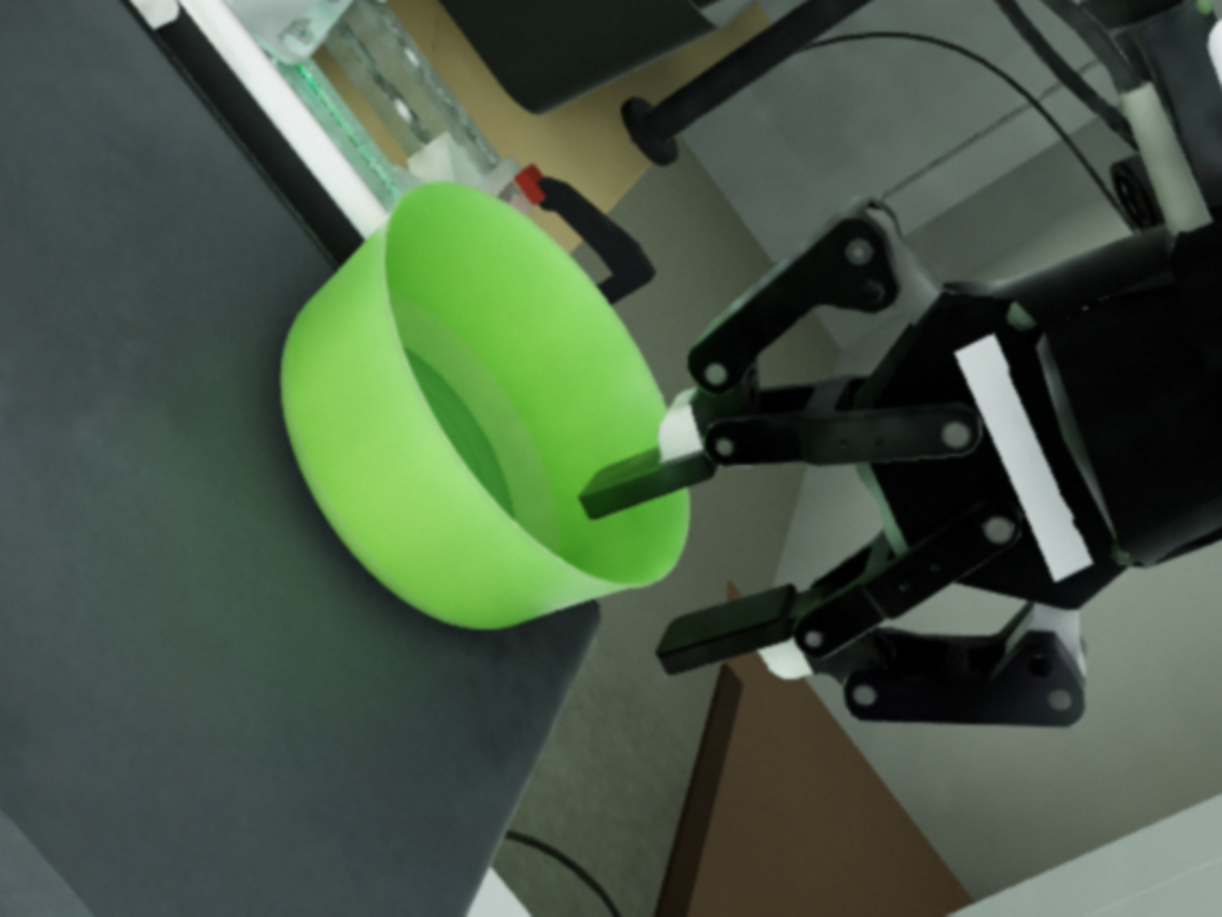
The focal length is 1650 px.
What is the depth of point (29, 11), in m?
0.410
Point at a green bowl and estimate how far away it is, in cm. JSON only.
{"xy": [418, 362], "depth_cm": 47.2}
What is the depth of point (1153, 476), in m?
0.355
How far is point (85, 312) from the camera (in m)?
0.370
